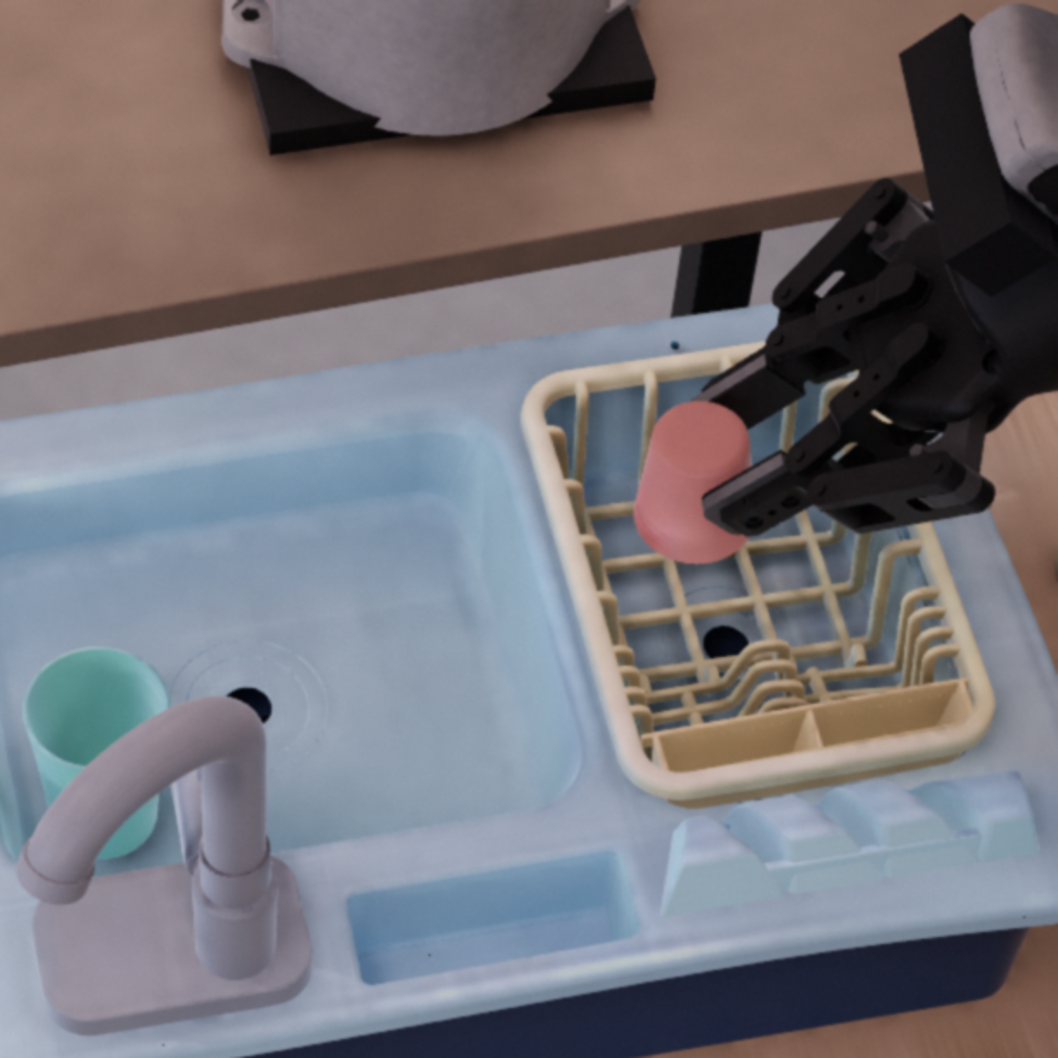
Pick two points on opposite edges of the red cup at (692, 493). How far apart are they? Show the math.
Actual size: about 5.9 cm
Edge pixels: (689, 563), (697, 401)
Apparent size = sqrt((697 - 689)^2 + (563 - 401)^2) = 162 px
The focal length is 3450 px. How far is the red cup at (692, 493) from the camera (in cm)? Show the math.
Depth = focal length * actual size / apparent size = 3450 * 5.9 / 162 = 125.6 cm
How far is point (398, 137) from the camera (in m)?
1.498
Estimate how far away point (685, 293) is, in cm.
207.6
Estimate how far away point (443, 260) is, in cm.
145.9
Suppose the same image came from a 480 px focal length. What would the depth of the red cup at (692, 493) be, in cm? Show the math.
Depth = focal length * actual size / apparent size = 480 * 5.9 / 162 = 17.5 cm
